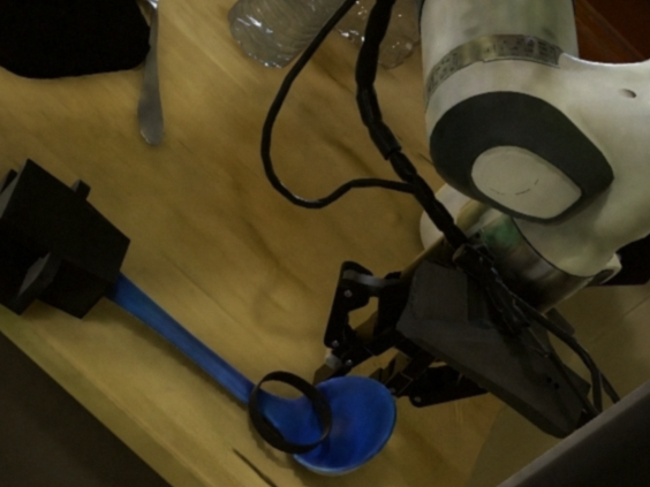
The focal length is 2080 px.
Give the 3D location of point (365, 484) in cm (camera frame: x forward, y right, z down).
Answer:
(143.0, 2.8, 16.5)

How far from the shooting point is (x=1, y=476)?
4.729ft

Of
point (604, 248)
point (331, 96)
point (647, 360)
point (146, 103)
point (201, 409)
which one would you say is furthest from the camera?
point (647, 360)

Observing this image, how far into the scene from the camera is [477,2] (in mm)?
1247

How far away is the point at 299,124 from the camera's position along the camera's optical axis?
1613mm

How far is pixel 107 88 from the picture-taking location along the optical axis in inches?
58.72

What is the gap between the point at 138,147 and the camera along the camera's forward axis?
4.844 ft

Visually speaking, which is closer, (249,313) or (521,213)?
(521,213)

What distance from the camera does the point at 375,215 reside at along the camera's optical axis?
1.610 metres

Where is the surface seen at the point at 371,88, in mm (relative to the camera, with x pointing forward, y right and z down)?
(1346, 30, -100)

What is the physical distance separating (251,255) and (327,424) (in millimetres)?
156

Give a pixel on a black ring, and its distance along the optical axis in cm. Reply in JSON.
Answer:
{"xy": [303, 387], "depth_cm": 141.0}

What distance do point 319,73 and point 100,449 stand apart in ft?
1.360

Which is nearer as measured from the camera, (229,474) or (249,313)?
(229,474)

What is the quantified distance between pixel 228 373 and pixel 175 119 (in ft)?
0.762

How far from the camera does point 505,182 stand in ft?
4.000

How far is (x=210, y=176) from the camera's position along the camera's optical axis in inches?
59.41

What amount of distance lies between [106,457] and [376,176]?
1.191ft
